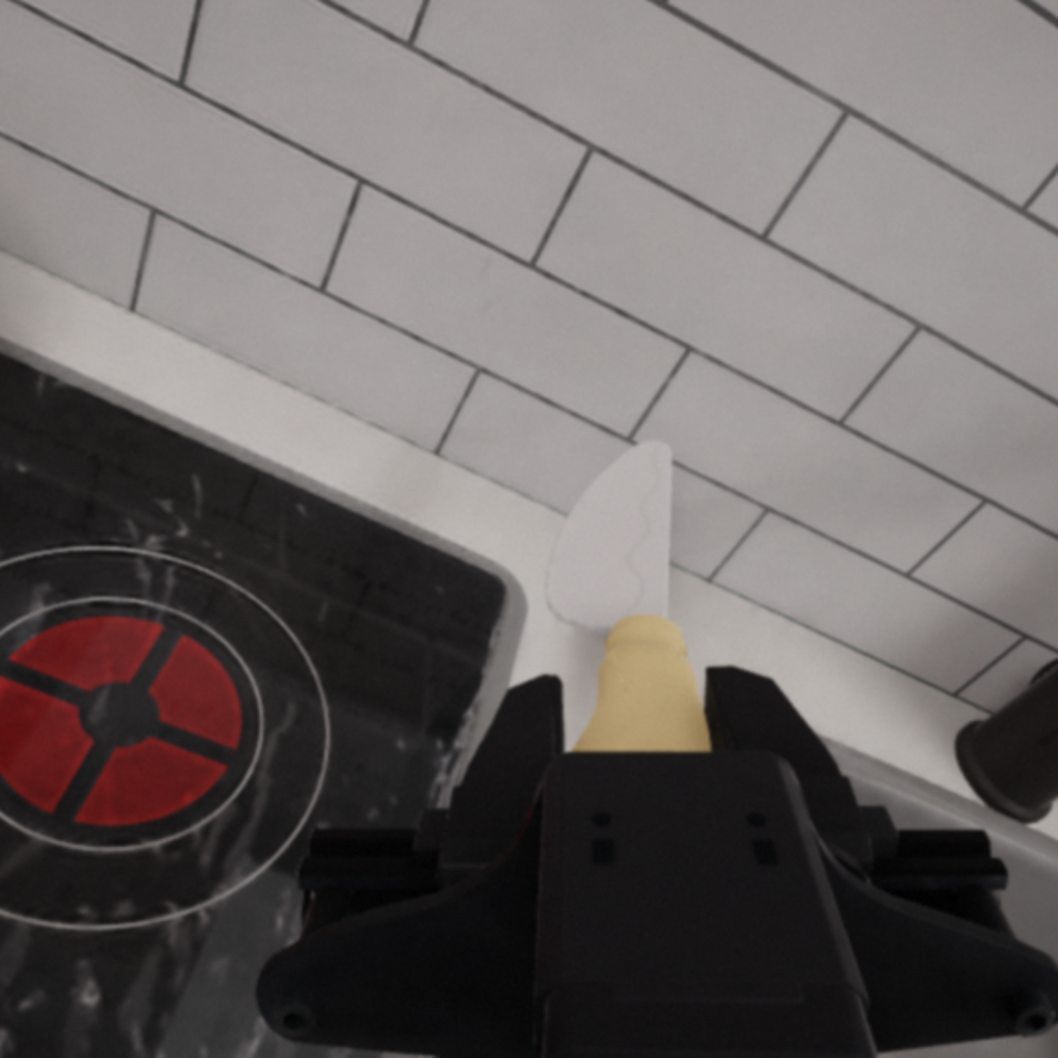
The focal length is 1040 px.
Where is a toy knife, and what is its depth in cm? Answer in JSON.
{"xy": [630, 558], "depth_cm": 23.7}
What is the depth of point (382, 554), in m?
0.28
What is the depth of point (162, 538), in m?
0.26
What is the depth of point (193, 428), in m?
0.28
